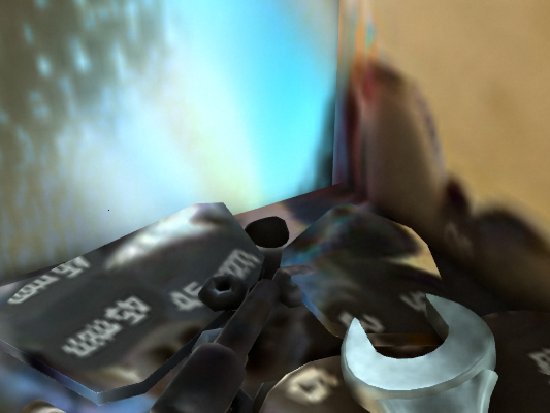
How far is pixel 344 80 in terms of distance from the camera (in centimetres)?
16.7

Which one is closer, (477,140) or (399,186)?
(477,140)

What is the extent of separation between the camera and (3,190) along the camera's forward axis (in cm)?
13.7

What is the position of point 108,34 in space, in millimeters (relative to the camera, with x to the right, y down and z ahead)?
(-38, -39, 134)

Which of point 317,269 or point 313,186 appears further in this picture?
point 313,186

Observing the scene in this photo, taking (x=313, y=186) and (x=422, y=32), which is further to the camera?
(x=313, y=186)

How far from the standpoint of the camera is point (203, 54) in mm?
147

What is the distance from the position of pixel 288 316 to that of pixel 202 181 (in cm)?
5.2

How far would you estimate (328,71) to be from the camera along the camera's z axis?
16.7 centimetres

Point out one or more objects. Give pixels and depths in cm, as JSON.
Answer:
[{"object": "silver open end wrench", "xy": [455, 370], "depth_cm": 9.2}, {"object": "black rounded knob", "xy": [259, 230], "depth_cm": 15.0}]

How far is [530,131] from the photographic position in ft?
0.386

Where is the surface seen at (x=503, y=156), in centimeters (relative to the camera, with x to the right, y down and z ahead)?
(5.0, -1.1, 12.5)

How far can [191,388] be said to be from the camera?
0.096 metres

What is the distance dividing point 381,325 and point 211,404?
0.040m

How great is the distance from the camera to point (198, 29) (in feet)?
0.472

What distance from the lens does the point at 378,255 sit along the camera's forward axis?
0.458ft

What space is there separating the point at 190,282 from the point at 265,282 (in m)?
0.019

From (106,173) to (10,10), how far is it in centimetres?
4.3
